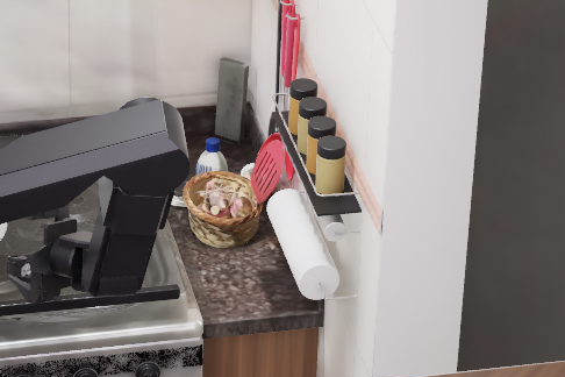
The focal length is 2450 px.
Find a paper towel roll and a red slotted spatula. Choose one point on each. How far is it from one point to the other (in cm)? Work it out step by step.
Paper towel roll: pixel (291, 236), depth ≈ 373.3 cm
Red slotted spatula: pixel (274, 146), depth ≈ 403.4 cm
Offset in the image plane ≈ 15.1 cm
Depth offset = 403.4 - 373.3 = 30.1 cm
Straight-line distance = √(offset in the image plane² + depth offset²) = √(15.1² + 30.1²) = 33.7 cm
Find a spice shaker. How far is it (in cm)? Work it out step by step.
Location: (327, 165)
Edges: (316, 164), (345, 165)
Size in the image = √((345 - 316)² + (165 - 164)²) = 29 px
Physical size ≈ 4.2 cm
Distance from the camera = focal length · physical size / size in the image = 2450 · 4.2 / 29 = 354.8 cm
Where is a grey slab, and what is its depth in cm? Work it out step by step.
Location: (226, 128)
Edges: (228, 138), (234, 59)
Size in the image = √((234 - 228)² + (138 - 59)²) = 79 px
Physical size ≈ 14.7 cm
Distance from the camera = focal length · physical size / size in the image = 2450 · 14.7 / 79 = 455.9 cm
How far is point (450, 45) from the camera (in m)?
3.336
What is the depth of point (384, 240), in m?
3.475
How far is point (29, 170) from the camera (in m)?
3.286
